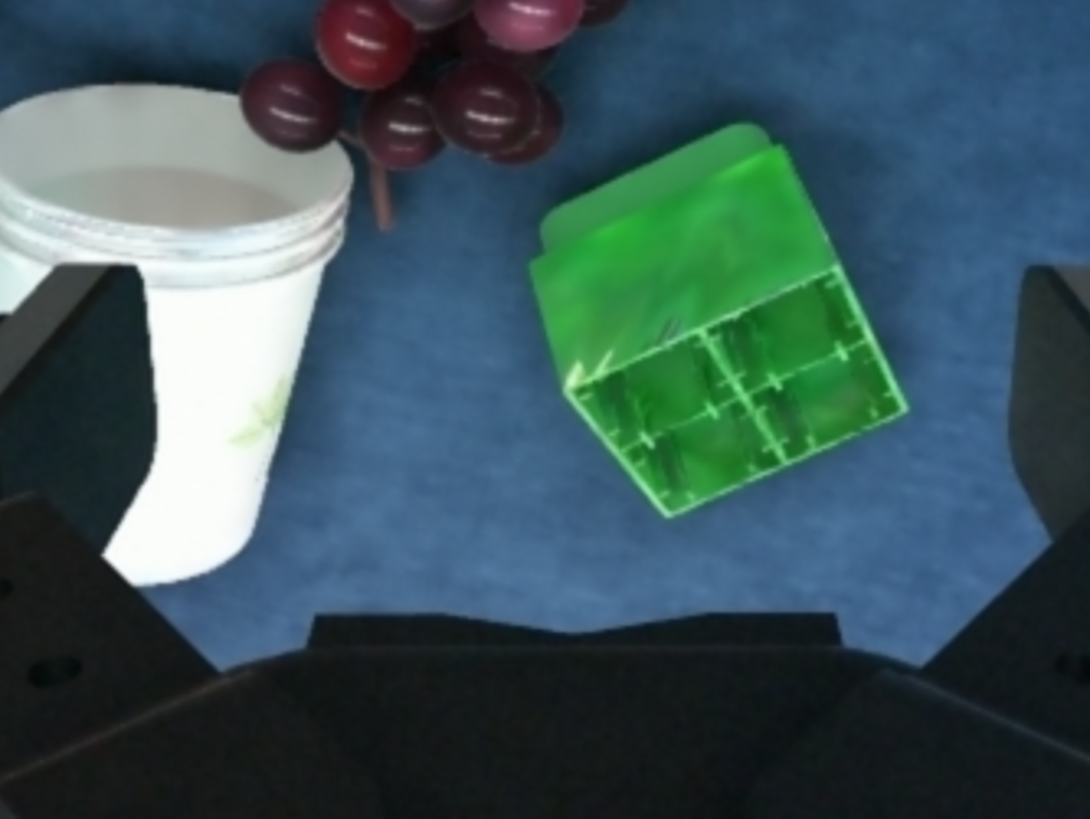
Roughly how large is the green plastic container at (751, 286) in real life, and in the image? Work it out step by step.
True size ~ 7.8 cm
Edge pixels: (630, 174), (770, 471)
Apparent size = sqrt((770 - 630)**2 + (471 - 174)**2) = 328 px
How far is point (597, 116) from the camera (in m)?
0.359
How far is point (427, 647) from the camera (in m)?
0.086
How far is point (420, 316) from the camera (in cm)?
37.1
